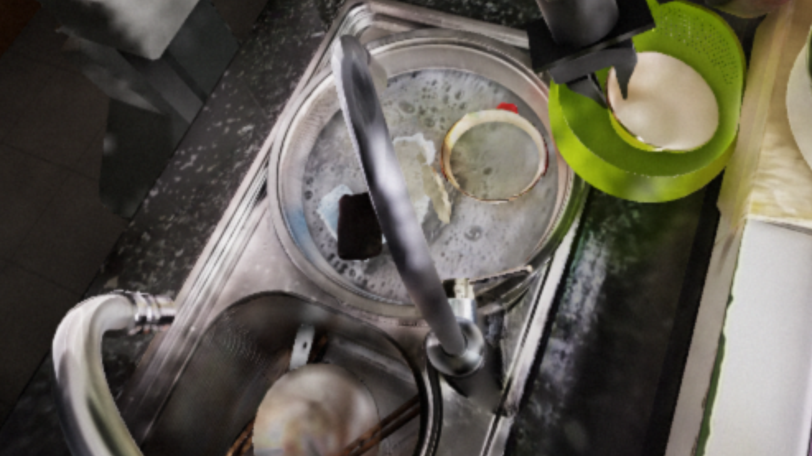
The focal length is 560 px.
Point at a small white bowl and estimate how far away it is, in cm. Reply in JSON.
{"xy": [664, 111], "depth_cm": 59.3}
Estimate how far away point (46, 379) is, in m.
0.580
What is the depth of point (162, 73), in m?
0.851
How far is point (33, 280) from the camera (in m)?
1.541
